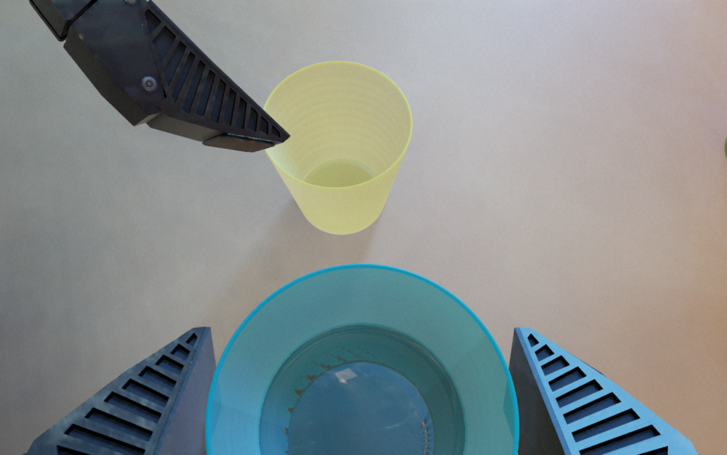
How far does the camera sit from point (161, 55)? Approximately 0.191 metres
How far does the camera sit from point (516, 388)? Approximately 0.143 metres
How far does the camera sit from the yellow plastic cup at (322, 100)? Approximately 0.327 metres
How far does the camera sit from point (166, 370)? Approximately 0.130 metres
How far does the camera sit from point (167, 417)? Approximately 0.118 metres
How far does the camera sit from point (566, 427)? Approximately 0.116 metres
